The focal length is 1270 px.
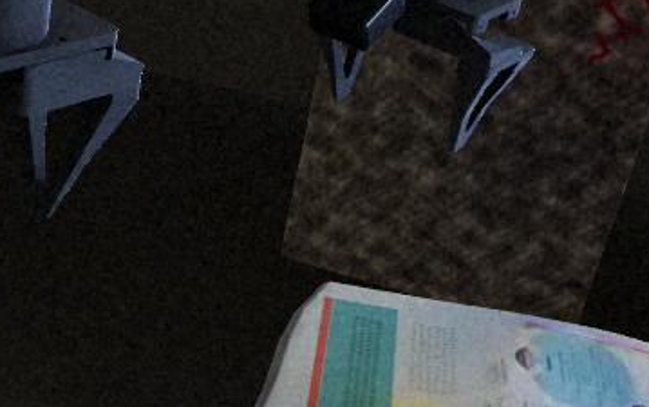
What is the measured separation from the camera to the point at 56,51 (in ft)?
1.619

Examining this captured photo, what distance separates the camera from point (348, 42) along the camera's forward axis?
731 millimetres

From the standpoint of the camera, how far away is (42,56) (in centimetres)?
48.8

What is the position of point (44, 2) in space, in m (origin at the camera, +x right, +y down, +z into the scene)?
(-0.108, -0.078, 0.485)

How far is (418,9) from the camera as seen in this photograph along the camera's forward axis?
2.561 ft

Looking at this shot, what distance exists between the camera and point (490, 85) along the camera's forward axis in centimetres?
82.3

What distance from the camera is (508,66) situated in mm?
790

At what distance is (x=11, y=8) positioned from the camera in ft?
1.545

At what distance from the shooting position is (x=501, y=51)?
0.772 meters

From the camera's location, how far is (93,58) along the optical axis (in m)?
0.517
